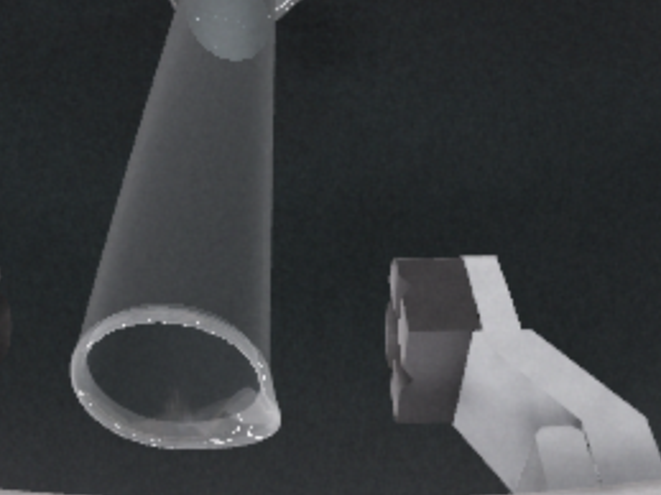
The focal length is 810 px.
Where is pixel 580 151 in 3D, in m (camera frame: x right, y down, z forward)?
(0.103, -0.038, 0.319)

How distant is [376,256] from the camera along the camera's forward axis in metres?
0.347

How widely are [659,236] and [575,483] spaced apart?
0.982 feet

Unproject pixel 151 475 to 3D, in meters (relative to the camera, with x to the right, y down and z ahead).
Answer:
(-0.099, 0.130, 0.439)

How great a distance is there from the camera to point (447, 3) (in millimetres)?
277

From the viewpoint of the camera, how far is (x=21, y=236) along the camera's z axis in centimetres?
33.1

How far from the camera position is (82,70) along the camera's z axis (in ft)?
0.936

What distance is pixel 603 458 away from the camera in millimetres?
82

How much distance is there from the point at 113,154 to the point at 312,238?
0.090 metres

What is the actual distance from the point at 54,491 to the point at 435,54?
1.102 ft

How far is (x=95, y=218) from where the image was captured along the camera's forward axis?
327mm

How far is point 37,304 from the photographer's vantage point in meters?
0.356

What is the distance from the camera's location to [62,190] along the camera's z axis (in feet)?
1.043

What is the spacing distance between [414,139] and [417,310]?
21.6cm

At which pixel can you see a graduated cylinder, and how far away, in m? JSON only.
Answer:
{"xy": [192, 386], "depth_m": 0.122}
